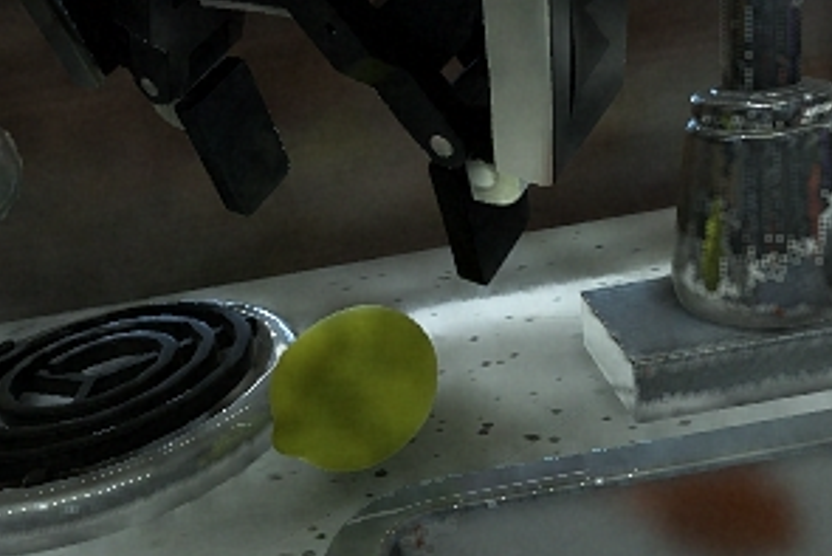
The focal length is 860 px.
**Question:** If I'm looking through this camera, how far away is the yellow lemon at pixel (339, 379), in centimeters? Roughly is fine.
**Answer:** 20 cm

**Question:** Would a 8 cm slot accommodate the yellow lemon at pixel (339, 379) widthwise?
**Answer:** Yes

